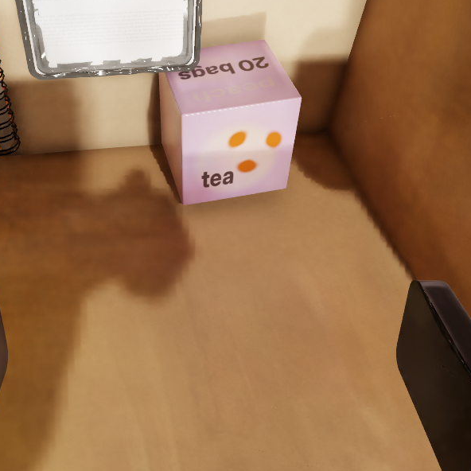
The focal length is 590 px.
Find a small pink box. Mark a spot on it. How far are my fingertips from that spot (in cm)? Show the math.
Where the fingertips would meet: pixel (199, 287), depth ≈ 13.4 cm
Small pink box: pixel (215, 136), depth ≈ 30.0 cm
Forward = object depth - fingertip depth = 30.0 - 13.4 = 16.6 cm
Right of the fingertips ≈ 0.9 cm
Down from the fingertips ≈ -6.8 cm
Distance = √(forward² + right² + down²) = √(16.6² + 0.9² + (-6.8)²) = 18.0 cm
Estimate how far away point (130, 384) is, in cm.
26.1
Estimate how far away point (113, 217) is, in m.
0.33
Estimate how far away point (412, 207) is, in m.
0.31
